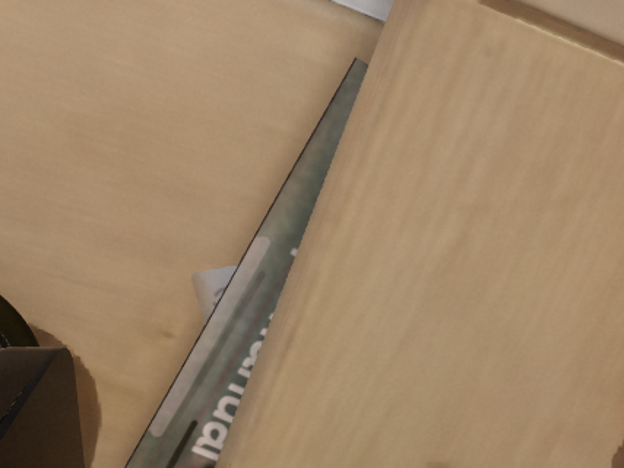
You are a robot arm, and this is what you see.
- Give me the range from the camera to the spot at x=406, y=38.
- approximately 16.6 cm
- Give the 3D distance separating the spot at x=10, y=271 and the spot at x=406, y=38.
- approximately 13.4 cm
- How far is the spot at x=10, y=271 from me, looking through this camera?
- approximately 20.6 cm
